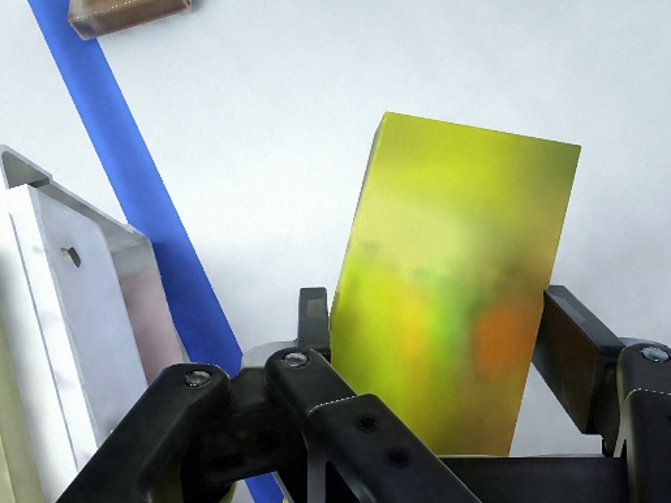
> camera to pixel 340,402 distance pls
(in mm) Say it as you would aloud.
Ninety-nine millimetres
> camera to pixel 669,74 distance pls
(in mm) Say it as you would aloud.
Three hundred four millimetres
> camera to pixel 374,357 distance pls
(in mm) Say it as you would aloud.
One hundred sixty millimetres
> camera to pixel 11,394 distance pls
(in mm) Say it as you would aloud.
One hundred forty-two millimetres
